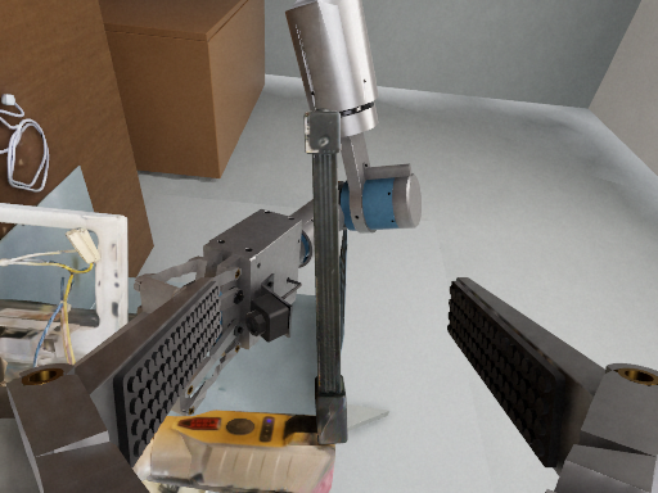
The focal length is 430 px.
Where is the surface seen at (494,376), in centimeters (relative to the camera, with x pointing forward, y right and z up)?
(11.2, 4.3, -3.4)

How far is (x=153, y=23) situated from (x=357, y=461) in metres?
1.204

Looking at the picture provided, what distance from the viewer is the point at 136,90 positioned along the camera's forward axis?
1.263 metres

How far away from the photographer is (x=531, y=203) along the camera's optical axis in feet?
5.037

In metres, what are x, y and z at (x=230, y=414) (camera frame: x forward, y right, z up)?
(0.218, -0.050, -0.085)

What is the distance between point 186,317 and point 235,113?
1562 mm

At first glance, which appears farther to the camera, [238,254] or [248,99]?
[248,99]

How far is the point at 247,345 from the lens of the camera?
331 millimetres

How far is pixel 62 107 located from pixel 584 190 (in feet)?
5.528

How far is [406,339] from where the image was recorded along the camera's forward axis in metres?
1.017

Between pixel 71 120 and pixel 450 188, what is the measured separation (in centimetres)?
120.9

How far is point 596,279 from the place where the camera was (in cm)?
125.0

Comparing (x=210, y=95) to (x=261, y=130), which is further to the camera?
(x=261, y=130)

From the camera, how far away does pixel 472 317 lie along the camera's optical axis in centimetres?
13.2

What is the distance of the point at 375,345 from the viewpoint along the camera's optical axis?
3.264ft

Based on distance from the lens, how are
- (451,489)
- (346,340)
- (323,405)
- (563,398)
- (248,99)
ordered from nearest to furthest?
(563,398) → (323,405) → (451,489) → (346,340) → (248,99)

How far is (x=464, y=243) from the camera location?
4.348 ft
